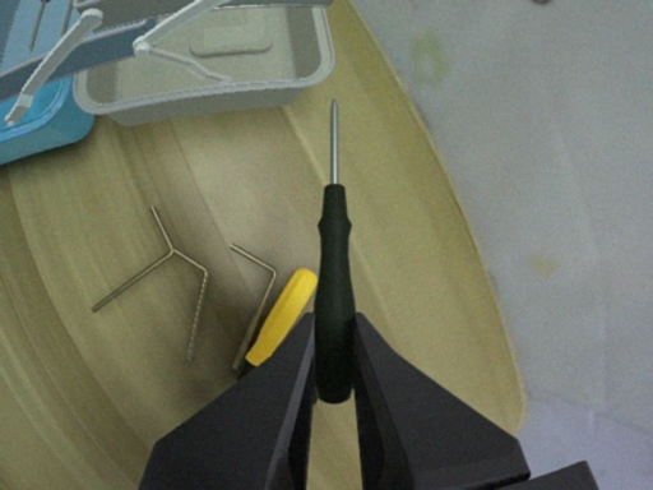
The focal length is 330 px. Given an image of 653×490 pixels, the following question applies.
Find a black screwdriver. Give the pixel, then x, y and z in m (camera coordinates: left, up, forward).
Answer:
[329, 391], at (-0.001, -0.049, 0.103)

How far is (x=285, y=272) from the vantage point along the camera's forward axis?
23.3cm

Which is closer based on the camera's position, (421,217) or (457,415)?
(457,415)

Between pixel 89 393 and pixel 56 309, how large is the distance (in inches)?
2.73

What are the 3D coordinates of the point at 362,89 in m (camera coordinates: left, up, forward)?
(-0.031, 0.131, 0.252)

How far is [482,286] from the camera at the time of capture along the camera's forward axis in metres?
0.287

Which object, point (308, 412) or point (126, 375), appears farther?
point (126, 375)

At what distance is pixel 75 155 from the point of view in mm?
186

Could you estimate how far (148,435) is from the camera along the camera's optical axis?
0.199 m

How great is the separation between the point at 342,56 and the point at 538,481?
0.292m

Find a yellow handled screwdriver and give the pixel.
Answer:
(278, 324)

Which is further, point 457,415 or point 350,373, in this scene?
point 350,373

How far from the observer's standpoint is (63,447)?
173 millimetres

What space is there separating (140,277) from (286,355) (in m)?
0.172

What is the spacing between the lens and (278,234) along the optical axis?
0.761ft

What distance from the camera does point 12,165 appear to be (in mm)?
167

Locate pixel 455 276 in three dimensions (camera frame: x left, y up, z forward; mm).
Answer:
(-117, -28, 277)

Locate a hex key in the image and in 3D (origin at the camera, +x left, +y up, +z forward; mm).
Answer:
(153,264), at (119, -14, 202)

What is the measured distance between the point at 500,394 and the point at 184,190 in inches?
14.51

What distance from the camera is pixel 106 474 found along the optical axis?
0.604 ft
